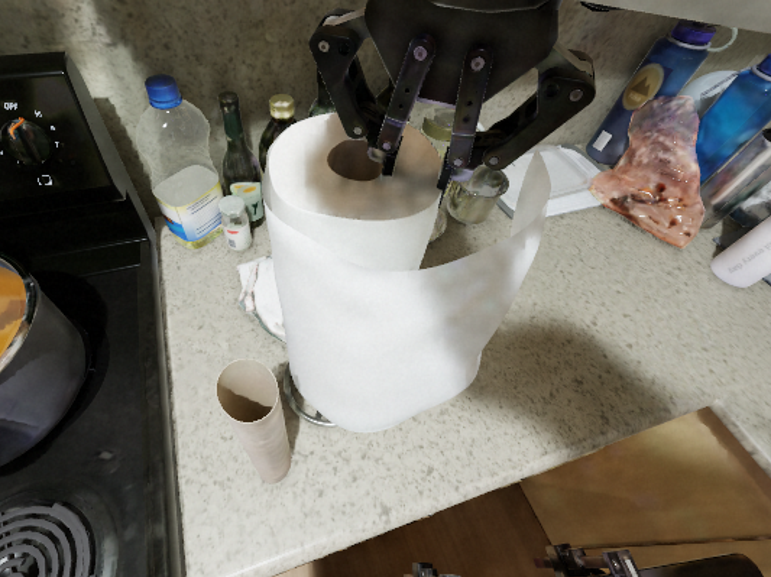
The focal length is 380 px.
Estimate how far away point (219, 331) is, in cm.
60.4
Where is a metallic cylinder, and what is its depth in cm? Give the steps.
Position in the image: (722, 200)
Edges: (731, 160), (757, 192)
Size in the image = √((757 − 731)² + (192 − 160)²) = 41 px
Real size ≈ 7.4 cm
Distance = focal length × real size / size in the image = 380 × 7.4 / 41 = 68.6 cm
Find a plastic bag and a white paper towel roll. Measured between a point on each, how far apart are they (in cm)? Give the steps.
Plastic bag: pixel (654, 182), depth ≈ 76.2 cm
White paper towel roll: pixel (342, 219), depth ≈ 22.0 cm
Difference in the image plane ≈ 66.1 cm
Depth difference = 76.2 − 22.0 = 54.2 cm
Total distance = √(difference in the image plane² + depth difference²) = √(66.1² + 54.2²) = 85.5 cm
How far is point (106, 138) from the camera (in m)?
0.52
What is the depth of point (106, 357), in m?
0.52
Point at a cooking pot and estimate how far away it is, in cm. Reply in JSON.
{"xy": [49, 344], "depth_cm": 41.9}
